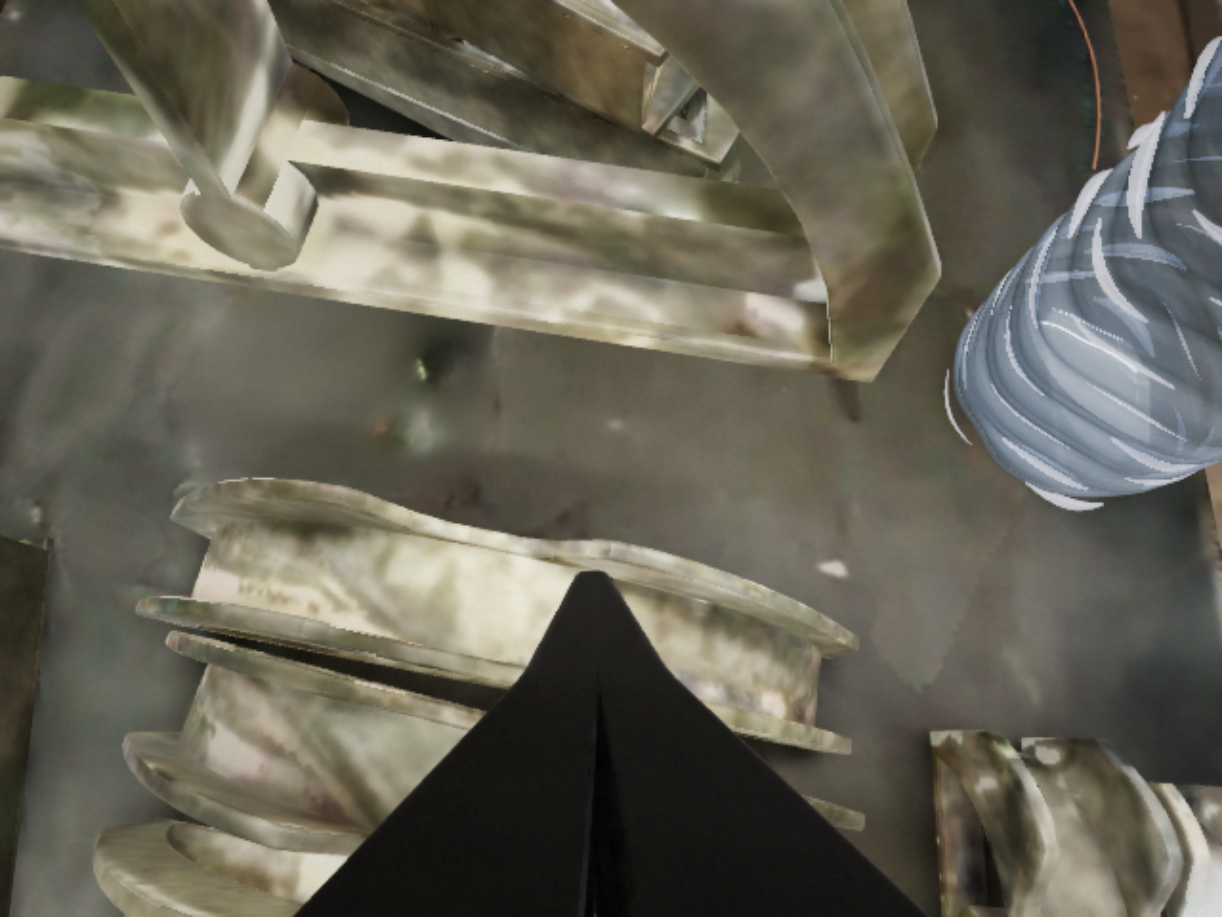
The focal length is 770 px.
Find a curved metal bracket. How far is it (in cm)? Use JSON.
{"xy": [254, 570], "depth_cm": 17.8}
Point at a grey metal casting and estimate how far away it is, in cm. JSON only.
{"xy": [289, 209], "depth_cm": 11.3}
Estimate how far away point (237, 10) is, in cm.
10.3
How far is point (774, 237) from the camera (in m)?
0.110
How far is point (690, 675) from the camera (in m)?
0.169
